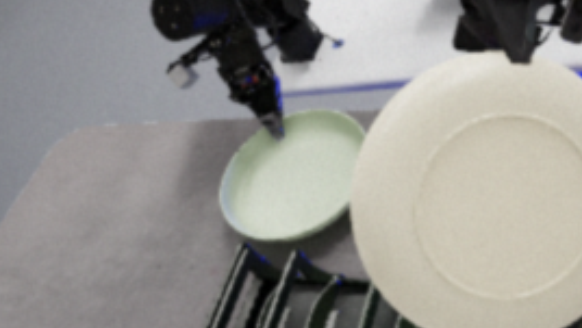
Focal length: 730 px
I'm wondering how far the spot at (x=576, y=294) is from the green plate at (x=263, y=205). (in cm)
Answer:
about 49.0 centimetres
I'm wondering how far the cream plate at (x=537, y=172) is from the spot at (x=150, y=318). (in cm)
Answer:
about 56.5 centimetres
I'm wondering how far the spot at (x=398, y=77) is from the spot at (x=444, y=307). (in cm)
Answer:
about 54.5 centimetres
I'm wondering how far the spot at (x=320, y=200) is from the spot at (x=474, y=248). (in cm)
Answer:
about 41.5 centimetres
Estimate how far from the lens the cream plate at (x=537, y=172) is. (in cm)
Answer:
about 44.0 centimetres
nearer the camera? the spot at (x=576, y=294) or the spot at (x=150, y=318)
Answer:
the spot at (x=576, y=294)
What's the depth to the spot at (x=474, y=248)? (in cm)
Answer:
about 44.6 centimetres
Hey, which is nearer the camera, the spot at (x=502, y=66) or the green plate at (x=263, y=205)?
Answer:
the spot at (x=502, y=66)
